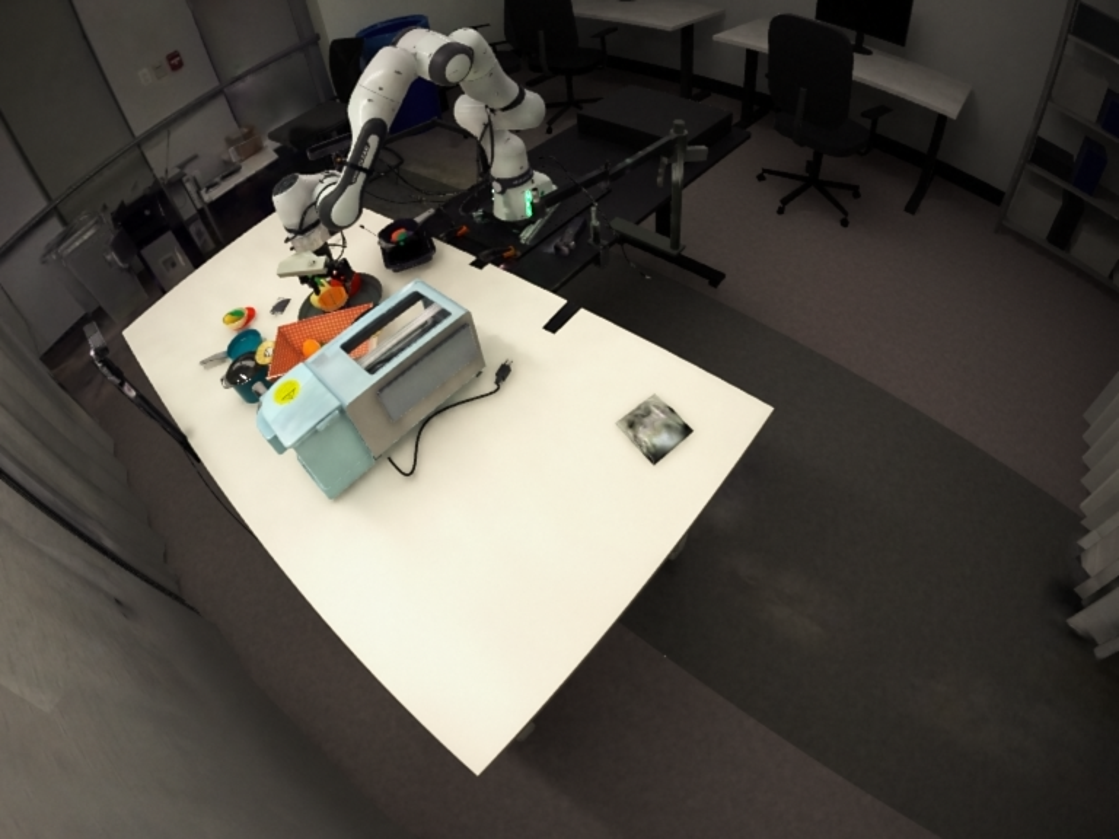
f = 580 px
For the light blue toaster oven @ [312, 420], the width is 0.25 metres.
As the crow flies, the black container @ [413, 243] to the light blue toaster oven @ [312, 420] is 0.75 metres.
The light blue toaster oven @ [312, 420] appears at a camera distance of 0.98 metres.
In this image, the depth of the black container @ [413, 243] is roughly 1.54 metres.
